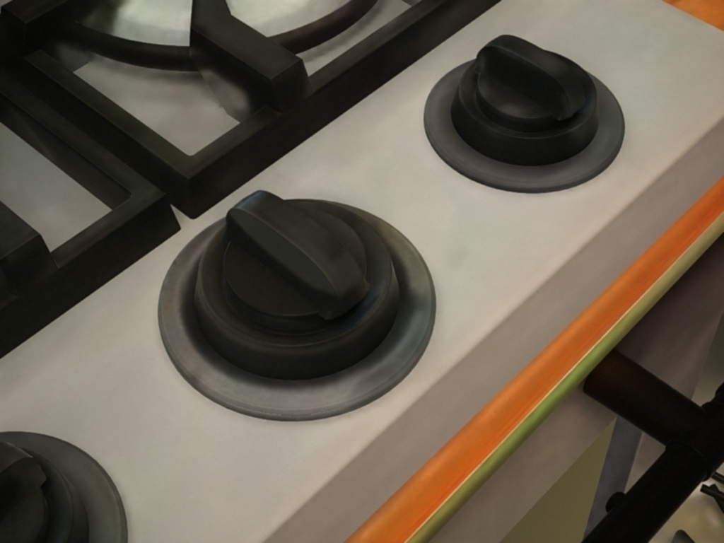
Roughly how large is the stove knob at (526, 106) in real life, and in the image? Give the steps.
Real span ≈ 3.6 cm
Edge pixels: (460, 79), (594, 135)
Span in the image = sqrt((594 - 460)^2 + (135 - 79)^2) = 145 px
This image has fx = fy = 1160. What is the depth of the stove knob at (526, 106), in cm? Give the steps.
Depth = focal length * real span / span in the image = 1160 * 3.6 / 145 = 28.8 cm
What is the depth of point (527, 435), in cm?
26.0
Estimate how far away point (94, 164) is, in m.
0.265
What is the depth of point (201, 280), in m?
0.242
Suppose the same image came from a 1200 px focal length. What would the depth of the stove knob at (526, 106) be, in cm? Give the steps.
Depth = focal length * real span / span in the image = 1200 * 3.6 / 145 = 29.8 cm
